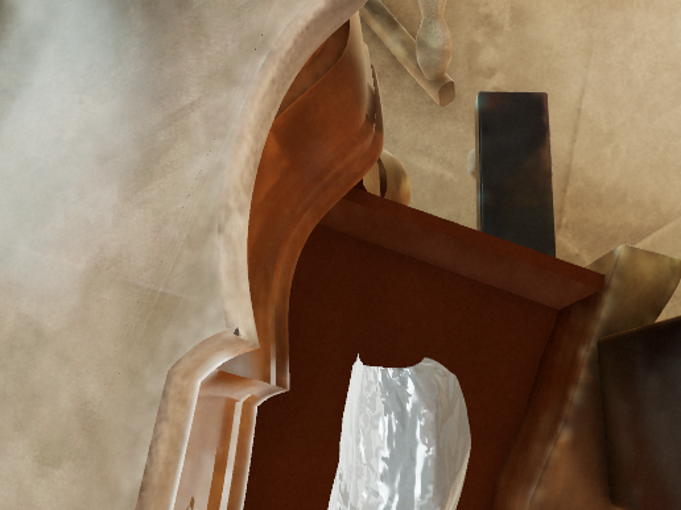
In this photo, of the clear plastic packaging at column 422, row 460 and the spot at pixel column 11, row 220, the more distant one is the clear plastic packaging at column 422, row 460.
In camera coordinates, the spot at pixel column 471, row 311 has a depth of 38.4 cm.
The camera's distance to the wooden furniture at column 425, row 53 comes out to 65.8 cm.
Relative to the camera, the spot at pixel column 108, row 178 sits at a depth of 17.3 cm.
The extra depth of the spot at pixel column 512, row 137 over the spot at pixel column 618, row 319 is 32.5 cm.
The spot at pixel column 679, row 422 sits 21.9 cm from the camera.
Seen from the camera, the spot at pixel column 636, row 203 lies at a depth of 72.9 cm.
